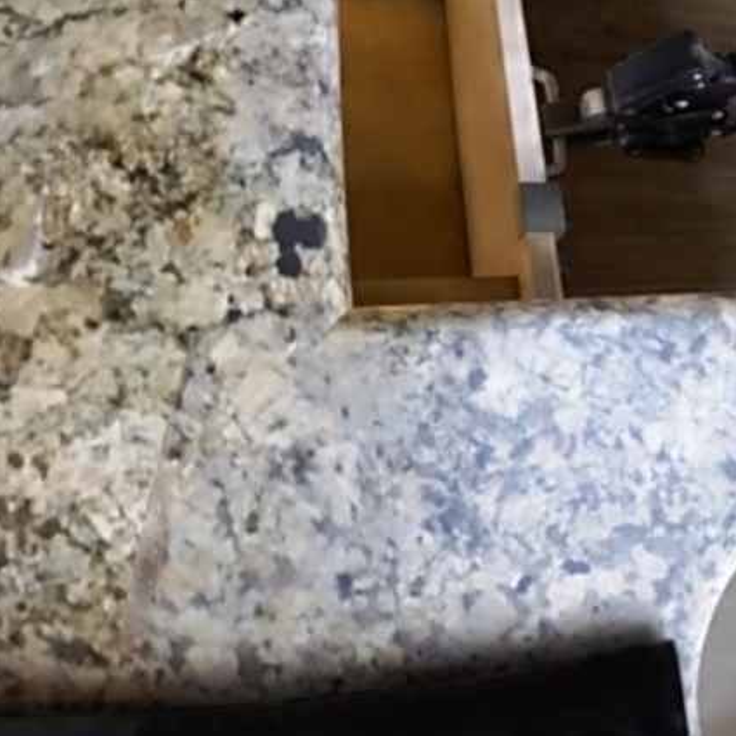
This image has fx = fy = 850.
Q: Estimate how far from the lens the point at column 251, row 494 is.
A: 29.7 centimetres.
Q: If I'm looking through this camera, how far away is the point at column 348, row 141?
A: 51.1 centimetres.
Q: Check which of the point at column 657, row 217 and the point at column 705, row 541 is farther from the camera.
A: The point at column 657, row 217.
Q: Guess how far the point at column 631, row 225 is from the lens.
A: 135.2 centimetres.
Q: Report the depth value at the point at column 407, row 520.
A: 30.1 centimetres.
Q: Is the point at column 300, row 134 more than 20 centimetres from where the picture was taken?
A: Yes.
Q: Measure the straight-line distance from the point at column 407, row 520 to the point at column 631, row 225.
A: 117.1 centimetres.
